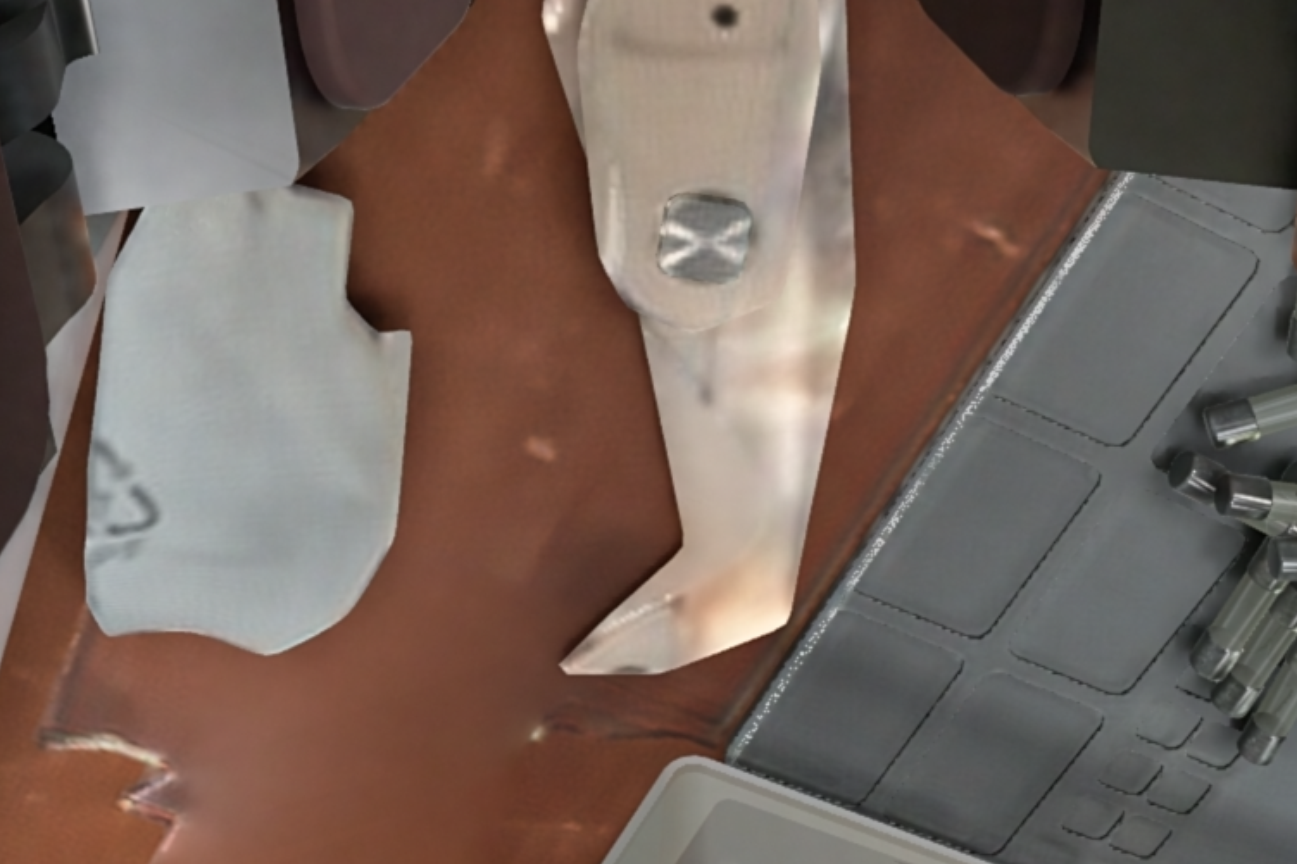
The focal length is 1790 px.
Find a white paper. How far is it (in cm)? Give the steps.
Position in the image: (299, 430)
Endpoints: (95, 402), (405, 430)
Span in pixels = √((405 - 95)² + (430 - 402)²) = 311 px
Real span ≈ 3.4 cm
Distance from the camera = focal length · real span / span in pixels = 1790 · 3.4 / 311 = 19.6 cm
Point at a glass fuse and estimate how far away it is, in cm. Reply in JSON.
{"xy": [1270, 495], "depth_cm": 20.5}
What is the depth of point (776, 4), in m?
0.178
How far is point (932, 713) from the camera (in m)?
0.233
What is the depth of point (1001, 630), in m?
0.226
